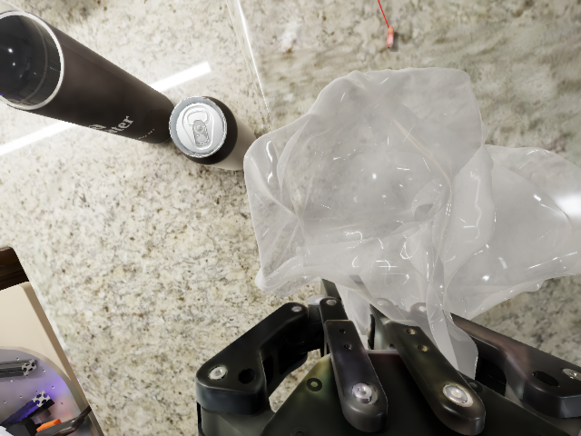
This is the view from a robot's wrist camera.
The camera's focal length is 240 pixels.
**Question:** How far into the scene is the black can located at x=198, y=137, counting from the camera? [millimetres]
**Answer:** 225 mm

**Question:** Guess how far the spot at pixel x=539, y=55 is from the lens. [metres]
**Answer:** 0.198 m

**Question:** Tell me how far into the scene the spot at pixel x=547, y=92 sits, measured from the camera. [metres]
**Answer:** 0.202 m

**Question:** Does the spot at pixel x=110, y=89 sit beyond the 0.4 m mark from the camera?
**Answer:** no

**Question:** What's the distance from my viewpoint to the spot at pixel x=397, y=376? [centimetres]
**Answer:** 8.0 cm

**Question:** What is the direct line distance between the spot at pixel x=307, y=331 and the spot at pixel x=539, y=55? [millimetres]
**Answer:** 289 mm

